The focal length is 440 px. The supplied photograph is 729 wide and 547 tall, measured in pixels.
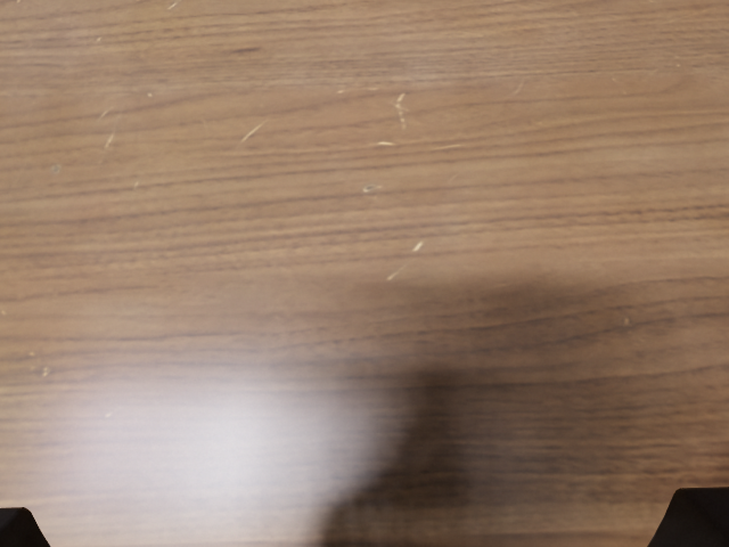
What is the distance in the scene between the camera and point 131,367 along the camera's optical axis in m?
0.19

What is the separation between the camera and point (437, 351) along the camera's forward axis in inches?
7.32

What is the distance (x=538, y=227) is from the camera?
0.652 feet

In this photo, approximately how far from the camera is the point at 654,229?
0.649 feet

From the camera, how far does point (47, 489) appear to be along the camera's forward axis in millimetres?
175

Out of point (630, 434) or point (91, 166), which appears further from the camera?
point (91, 166)

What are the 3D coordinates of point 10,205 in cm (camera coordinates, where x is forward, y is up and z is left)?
(20.5, 3.1, 16.4)

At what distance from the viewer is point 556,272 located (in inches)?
7.62

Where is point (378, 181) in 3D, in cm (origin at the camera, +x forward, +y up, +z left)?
(20.5, 4.3, -0.7)

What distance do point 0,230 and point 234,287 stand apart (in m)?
0.11

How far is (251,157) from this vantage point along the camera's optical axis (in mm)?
209

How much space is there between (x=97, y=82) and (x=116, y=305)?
116 millimetres

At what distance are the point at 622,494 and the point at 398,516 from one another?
88mm

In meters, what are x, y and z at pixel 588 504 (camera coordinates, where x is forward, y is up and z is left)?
(0.171, -0.089, -0.087)

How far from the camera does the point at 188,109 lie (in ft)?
0.71

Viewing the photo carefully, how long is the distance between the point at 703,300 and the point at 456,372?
4.40 inches

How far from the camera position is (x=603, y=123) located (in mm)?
211

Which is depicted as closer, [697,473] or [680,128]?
[697,473]

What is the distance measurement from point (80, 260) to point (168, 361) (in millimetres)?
63

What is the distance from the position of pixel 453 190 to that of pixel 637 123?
0.314 feet

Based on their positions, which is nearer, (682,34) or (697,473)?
(697,473)
